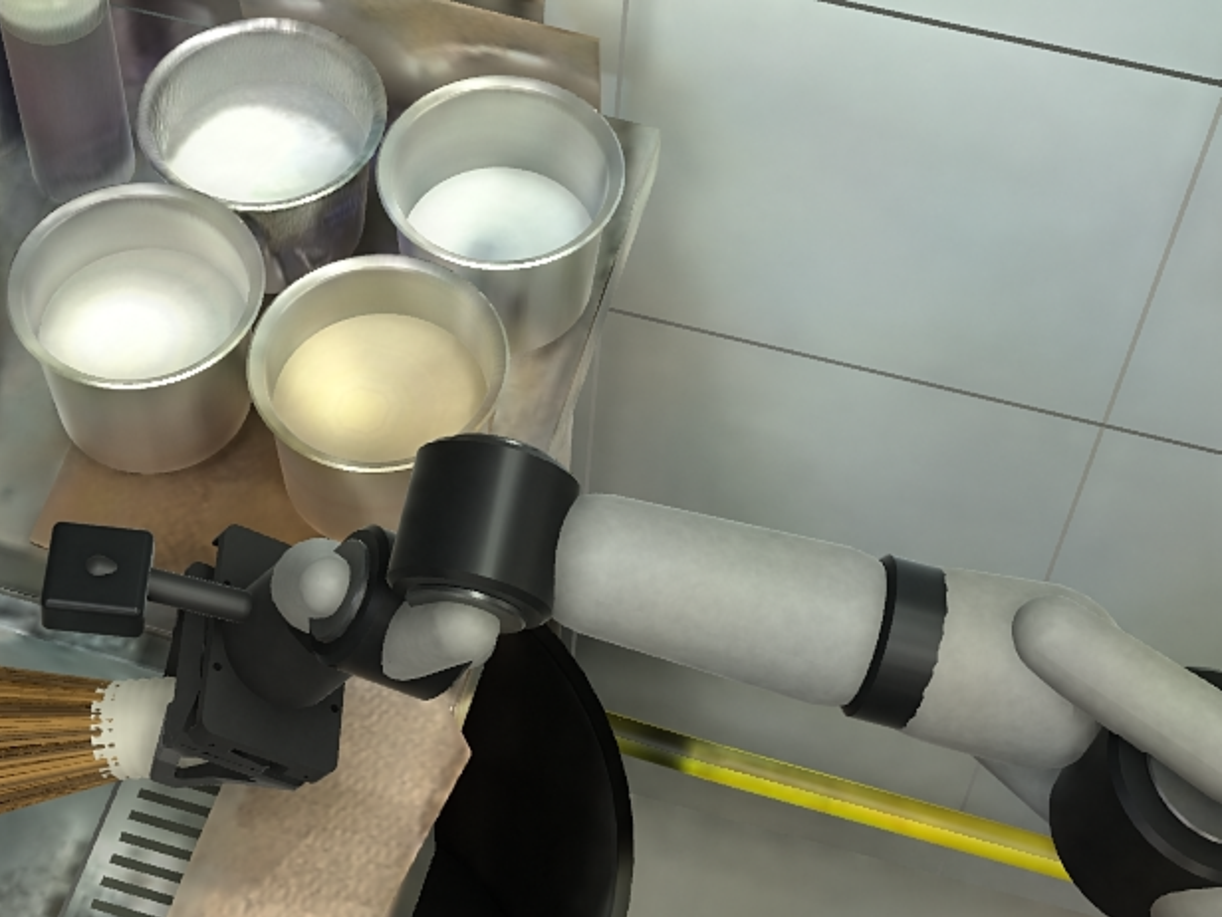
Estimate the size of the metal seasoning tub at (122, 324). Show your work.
True size ≈ 14.3 cm
Opposite edges: (88, 192), (218, 451)
Size in pixels = √((218 - 88)² + (451 - 192)²) = 290 px
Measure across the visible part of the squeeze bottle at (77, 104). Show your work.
True size ≈ 5.5 cm
Opposite edges: (19, 115), (124, 97)
Size in pixels = √((124 - 19)² + (115 - 97)²) = 107 px
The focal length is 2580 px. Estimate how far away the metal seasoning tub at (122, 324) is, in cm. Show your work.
Distance = focal length · true size / size in pixels = 2580 · 14.3 / 290 = 127.2 cm
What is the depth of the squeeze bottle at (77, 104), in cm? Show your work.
Distance = focal length · true size / size in pixels = 2580 · 5.5 / 107 = 132.6 cm
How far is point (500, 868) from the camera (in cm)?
198.2
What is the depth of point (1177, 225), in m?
1.374
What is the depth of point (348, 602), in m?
0.983
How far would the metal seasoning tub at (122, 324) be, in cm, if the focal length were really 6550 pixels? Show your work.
Distance = focal length · true size / size in pixels = 6550 · 14.3 / 290 = 323.0 cm
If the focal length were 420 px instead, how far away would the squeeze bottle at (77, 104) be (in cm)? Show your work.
Distance = focal length · true size / size in pixels = 420 · 5.5 / 107 = 21.6 cm
